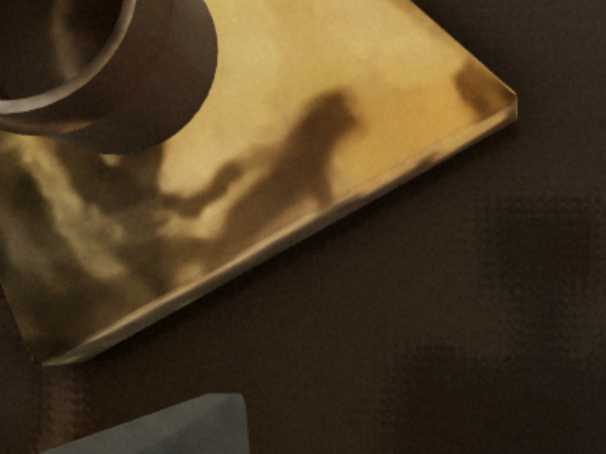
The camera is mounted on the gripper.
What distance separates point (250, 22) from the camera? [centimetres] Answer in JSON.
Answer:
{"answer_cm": 16.4}
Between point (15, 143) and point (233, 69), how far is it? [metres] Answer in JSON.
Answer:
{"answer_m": 0.036}
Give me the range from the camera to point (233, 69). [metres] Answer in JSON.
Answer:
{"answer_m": 0.164}
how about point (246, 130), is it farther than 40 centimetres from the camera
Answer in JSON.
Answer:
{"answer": false}
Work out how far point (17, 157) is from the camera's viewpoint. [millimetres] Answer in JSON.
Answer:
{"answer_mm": 170}
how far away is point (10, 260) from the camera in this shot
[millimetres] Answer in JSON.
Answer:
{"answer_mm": 168}
